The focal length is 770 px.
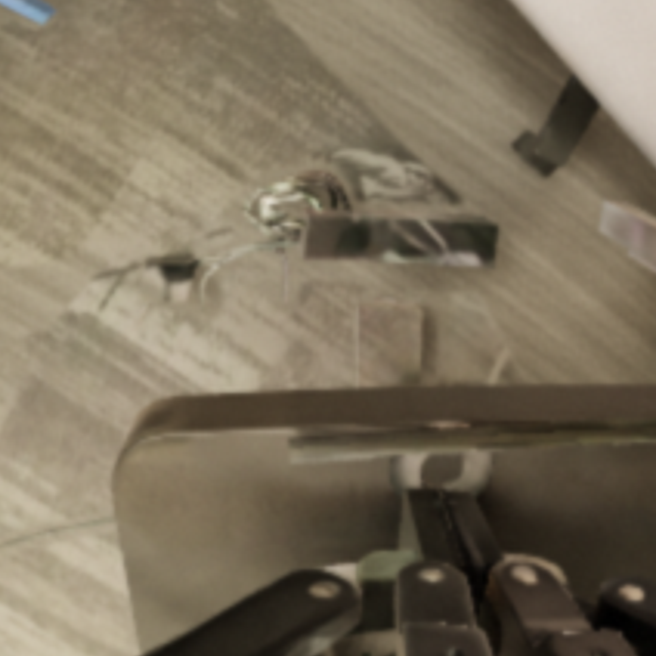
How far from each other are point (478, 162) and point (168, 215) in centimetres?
36.2

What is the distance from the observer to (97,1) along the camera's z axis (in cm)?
81.1

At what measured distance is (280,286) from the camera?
0.922 m

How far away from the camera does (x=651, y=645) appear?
108 mm

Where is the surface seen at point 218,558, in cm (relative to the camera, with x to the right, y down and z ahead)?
(-2.6, 5.4, 17.3)

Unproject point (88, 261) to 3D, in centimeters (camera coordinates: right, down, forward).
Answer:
(-28.8, -8.8, 90.6)

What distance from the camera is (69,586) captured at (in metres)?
1.053

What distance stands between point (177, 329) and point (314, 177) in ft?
0.834

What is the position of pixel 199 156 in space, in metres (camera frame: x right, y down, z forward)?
(-0.144, -0.202, 0.871)

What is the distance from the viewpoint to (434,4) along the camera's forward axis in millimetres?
821

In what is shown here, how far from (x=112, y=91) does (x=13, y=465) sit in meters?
0.519

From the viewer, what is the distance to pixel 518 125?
2.835 ft

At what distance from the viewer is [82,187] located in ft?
2.880

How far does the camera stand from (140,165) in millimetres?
873

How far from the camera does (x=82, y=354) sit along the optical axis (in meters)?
0.942
